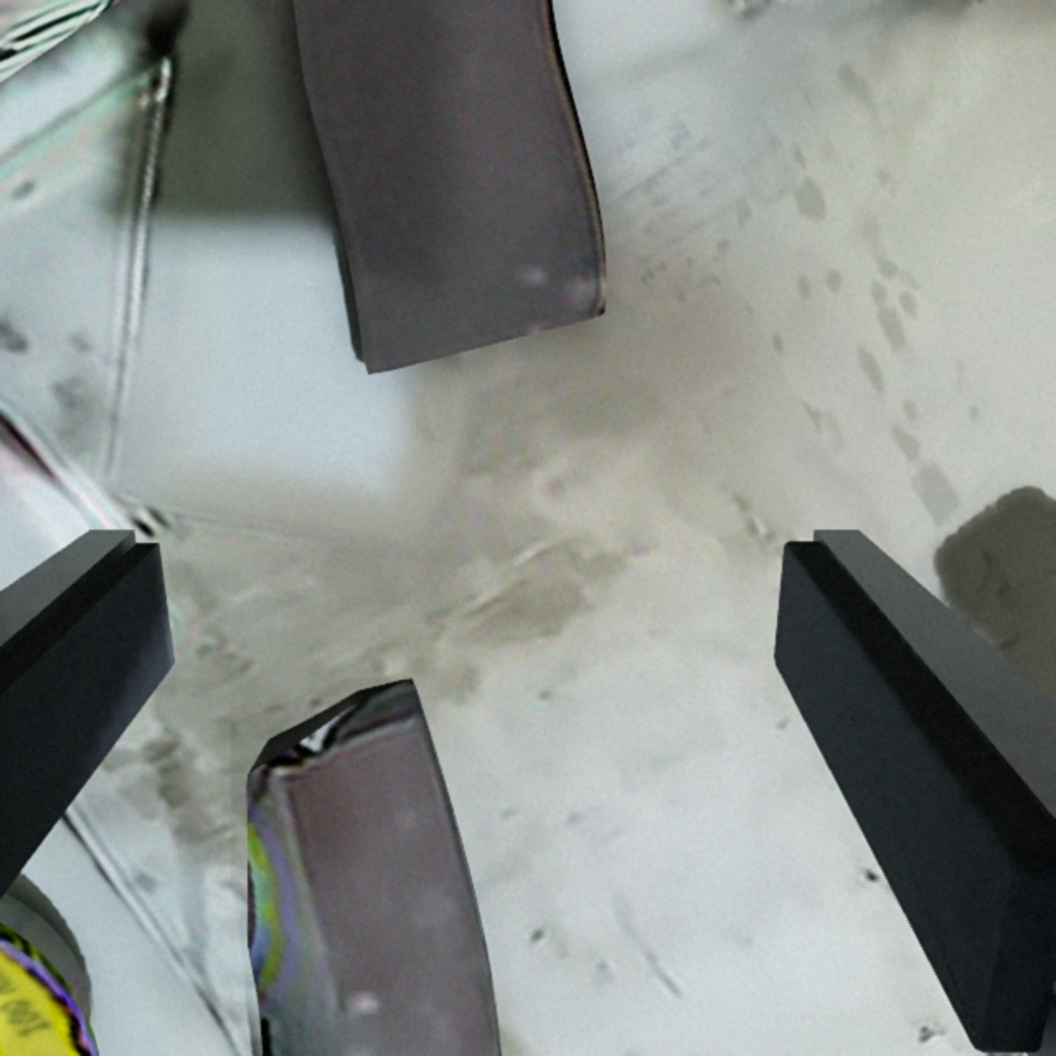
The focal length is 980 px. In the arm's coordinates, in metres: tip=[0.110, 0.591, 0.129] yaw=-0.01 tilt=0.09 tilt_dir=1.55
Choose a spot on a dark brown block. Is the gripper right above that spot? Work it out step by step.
Dark brown block: at (459, 165)
Where the gripper would land: (503, 421)
Error right in the picture ≈ -0.008 m
Error up in the picture ≈ 0.049 m
Picture right, in the arm's axes = (cos(yaw), sin(yaw)) = (cos(-0.01), sin(-0.01)) = (1.000, -0.010)
Picture up, in the arm's axes = (-sin(yaw), cos(yaw)) = (0.010, 1.000)
Move = error right × picture right + error up × picture up = -0.008 × (1.000, -0.010) + 0.049 × (0.010, 1.000) = (-0.008, 0.049) m
New position = tip + move = (0.110, 0.591) + (-0.008, 0.049) = (0.102, 0.640) m
Length of the move = √((-0.008)² + 0.049²) = 0.050 m
Lined up (within 0.02 m)? 0.050 ≥ 0.02, so no
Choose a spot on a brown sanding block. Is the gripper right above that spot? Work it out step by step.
Brown sanding block: at (319, 807)
Where the gripper would land: (503, 421)
Error right in the picture ≈ -0.040 m
Error up in the picture ≈ -0.081 m
Picture right, in the arm's axes = (cos(yaw), sin(yaw)) = (cos(-0.01), sin(-0.01)) = (1.000, -0.010)
Picture up, in the arm's axes = (-sin(yaw), cos(yaw)) = (0.010, 1.000)
Move = error right × picture right + error up × picture up = -0.040 × (1.000, -0.010) + (-0.081) × (0.010, 1.000) = (-0.041, -0.081) m
New position = tip + move = (0.110, 0.591) + (-0.041, -0.081) = (0.069, 0.510) m
Length of the move = √((-0.041)² + (-0.081)²) = 0.091 m
Lined up (within 0.02 m)? 0.091 ≥ 0.02, so no
